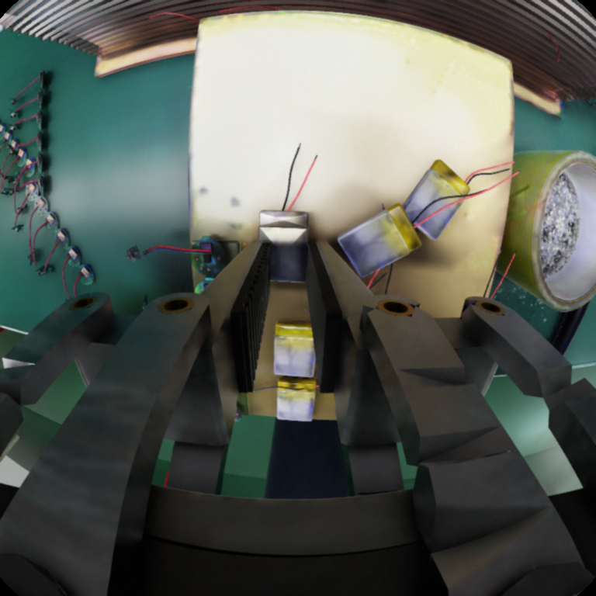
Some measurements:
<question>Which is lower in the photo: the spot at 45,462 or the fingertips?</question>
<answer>the spot at 45,462</answer>
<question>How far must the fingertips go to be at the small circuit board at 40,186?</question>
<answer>19.9 cm</answer>
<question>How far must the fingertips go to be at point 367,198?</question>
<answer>4.3 cm</answer>
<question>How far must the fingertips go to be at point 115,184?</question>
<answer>13.4 cm</answer>
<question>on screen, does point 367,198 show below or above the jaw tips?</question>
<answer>above</answer>
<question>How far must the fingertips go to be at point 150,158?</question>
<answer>11.4 cm</answer>
